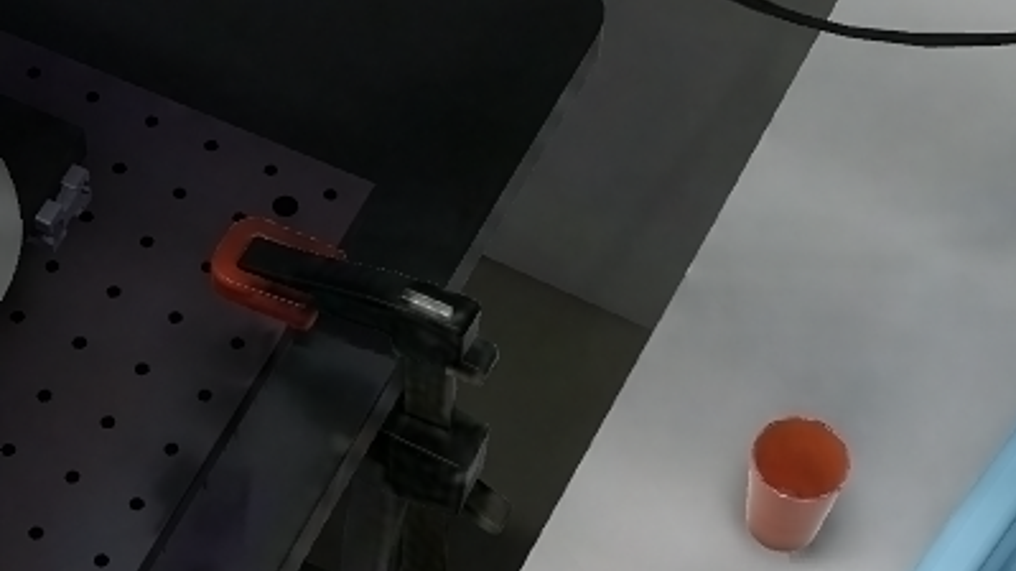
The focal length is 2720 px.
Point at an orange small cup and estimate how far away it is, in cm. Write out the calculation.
Position in the image: (785, 500)
Opposite edges: (759, 542), (819, 422)
Size in pixels = sqrt((819 - 759)^2 + (542 - 422)^2) = 134 px
Actual size: about 5.9 cm
Depth = focal length * actual size / size in pixels = 2720 * 5.9 / 134 = 119.8 cm
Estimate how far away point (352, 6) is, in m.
1.115
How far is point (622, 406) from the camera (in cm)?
116.9
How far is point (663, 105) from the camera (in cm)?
177.0
